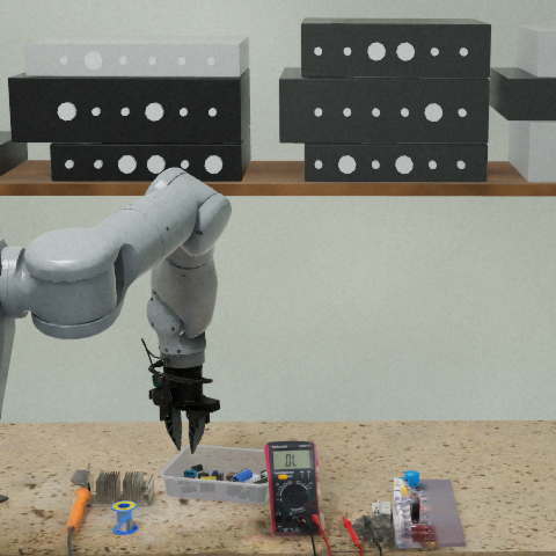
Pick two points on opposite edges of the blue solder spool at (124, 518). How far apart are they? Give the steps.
True size ≈ 5.6 cm
Edges: (123, 500), (125, 535)
Size in pixels = √((125 − 123)² + (535 − 500)²) = 35 px
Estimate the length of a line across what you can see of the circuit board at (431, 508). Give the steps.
True size ≈ 11.6 cm
Edges: (392, 509), (457, 508)
Size in pixels = √((457 − 392)² + (509 − 508)²) = 65 px
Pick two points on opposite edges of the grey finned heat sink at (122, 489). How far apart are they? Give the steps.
True size ≈ 9.7 cm
Edges: (96, 489), (154, 489)
Size in pixels = 154 − 96 = 58 px
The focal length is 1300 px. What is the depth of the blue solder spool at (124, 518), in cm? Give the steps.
Depth = focal length × true size ÷ size in pixels = 1300 × 5.6 ÷ 35 = 208.0 cm
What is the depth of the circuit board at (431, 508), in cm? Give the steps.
Depth = focal length × true size ÷ size in pixels = 1300 × 11.6 ÷ 65 = 232.0 cm
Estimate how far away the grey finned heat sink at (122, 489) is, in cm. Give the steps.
Depth = focal length × true size ÷ size in pixels = 1300 × 9.7 ÷ 58 = 217.4 cm
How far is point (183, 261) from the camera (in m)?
2.023
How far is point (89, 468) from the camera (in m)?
2.322
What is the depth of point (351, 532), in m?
2.108
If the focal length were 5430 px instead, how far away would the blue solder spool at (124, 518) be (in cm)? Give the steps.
Depth = focal length × true size ÷ size in pixels = 5430 × 5.6 ÷ 35 = 868.8 cm
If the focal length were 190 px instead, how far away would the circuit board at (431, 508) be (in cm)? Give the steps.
Depth = focal length × true size ÷ size in pixels = 190 × 11.6 ÷ 65 = 33.9 cm
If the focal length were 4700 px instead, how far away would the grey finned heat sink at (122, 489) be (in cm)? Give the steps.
Depth = focal length × true size ÷ size in pixels = 4700 × 9.7 ÷ 58 = 786.0 cm
